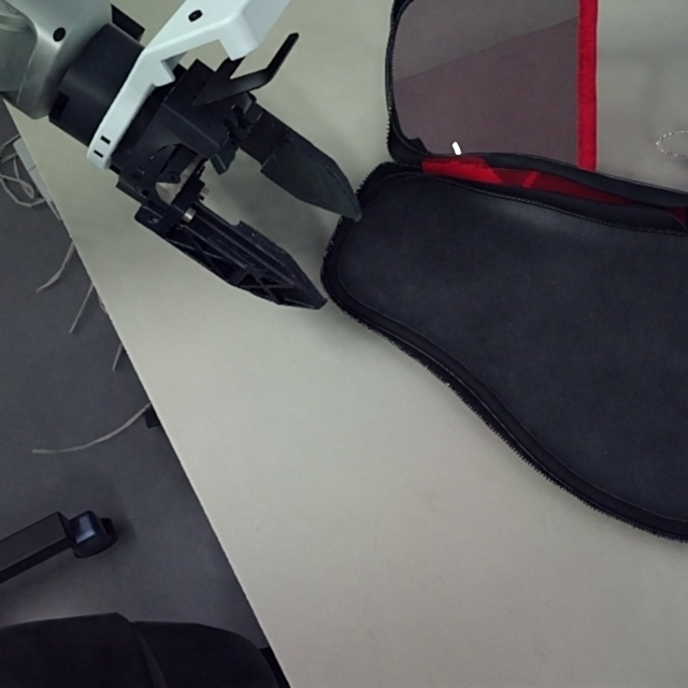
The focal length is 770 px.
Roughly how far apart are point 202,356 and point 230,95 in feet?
0.484

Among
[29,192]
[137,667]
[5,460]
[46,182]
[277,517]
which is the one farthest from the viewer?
[29,192]

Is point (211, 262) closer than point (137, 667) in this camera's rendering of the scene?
Yes

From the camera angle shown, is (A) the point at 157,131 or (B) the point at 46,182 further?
(B) the point at 46,182

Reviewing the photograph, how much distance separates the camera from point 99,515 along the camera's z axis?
3.745 ft

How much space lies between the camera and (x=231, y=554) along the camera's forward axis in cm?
34.7

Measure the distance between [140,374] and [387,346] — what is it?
0.415 feet

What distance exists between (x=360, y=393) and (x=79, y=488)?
90.0 cm

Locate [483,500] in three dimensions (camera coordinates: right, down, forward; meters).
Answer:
(0.064, 0.072, 0.356)

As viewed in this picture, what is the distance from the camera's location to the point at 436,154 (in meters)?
0.426

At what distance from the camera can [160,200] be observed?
307 mm

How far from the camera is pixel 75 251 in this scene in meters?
1.368

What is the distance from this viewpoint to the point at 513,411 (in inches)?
14.71

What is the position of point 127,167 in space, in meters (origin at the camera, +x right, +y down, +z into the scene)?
(-0.090, -0.074, 0.321)

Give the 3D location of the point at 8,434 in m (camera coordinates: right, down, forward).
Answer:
(-0.526, 0.142, 1.205)

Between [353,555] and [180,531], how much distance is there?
839 mm

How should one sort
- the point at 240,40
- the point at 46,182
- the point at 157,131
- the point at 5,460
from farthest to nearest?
the point at 5,460 → the point at 46,182 → the point at 157,131 → the point at 240,40

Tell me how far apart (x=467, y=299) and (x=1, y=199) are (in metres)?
1.261

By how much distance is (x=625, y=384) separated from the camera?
1.246ft

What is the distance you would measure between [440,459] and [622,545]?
8.9cm

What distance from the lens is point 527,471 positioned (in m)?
0.362

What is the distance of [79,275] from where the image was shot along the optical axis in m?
1.343

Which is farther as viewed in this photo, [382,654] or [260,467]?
[260,467]
